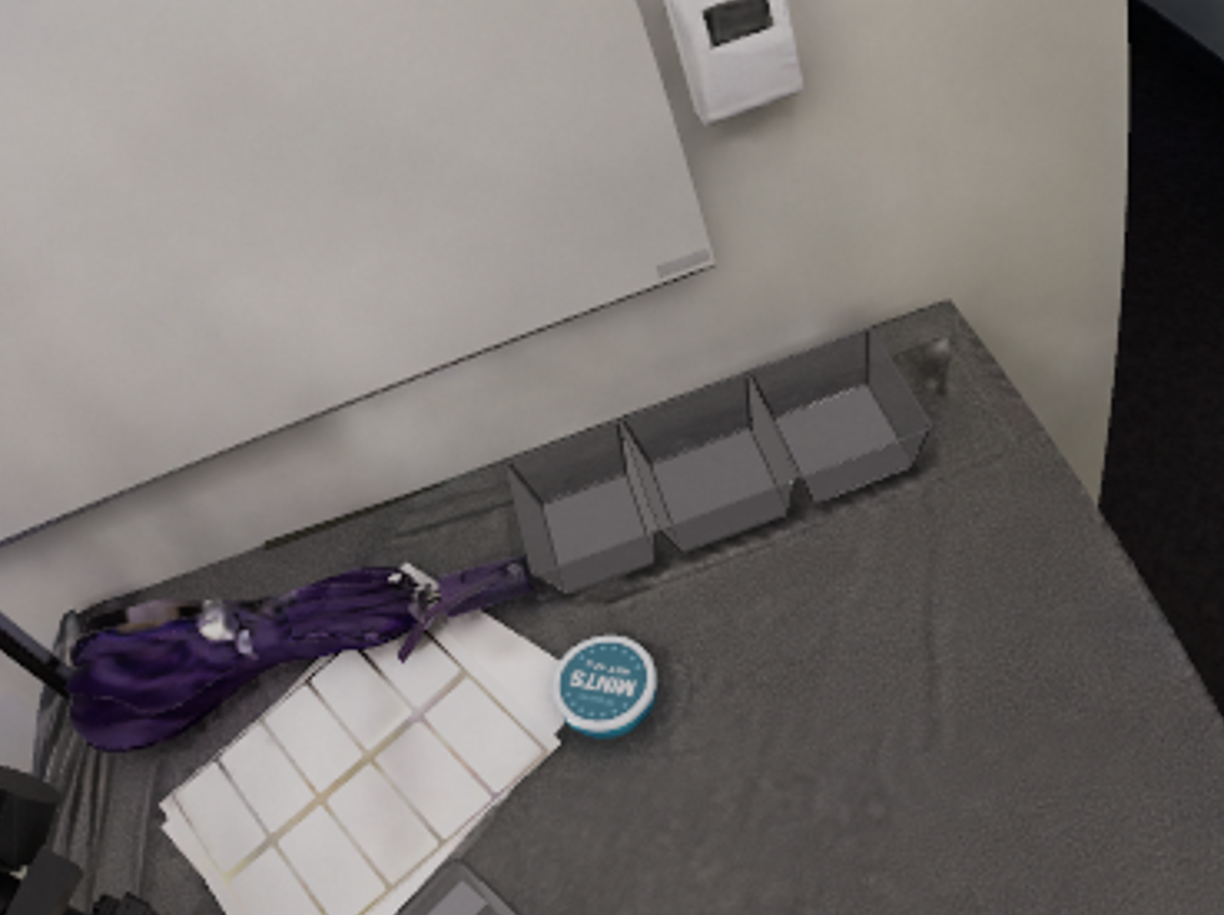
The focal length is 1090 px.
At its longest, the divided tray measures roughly three hundred thirty-three millimetres.
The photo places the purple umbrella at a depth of eight hundred seventy-eight millimetres.
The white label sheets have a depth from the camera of eight hundred three millimetres.
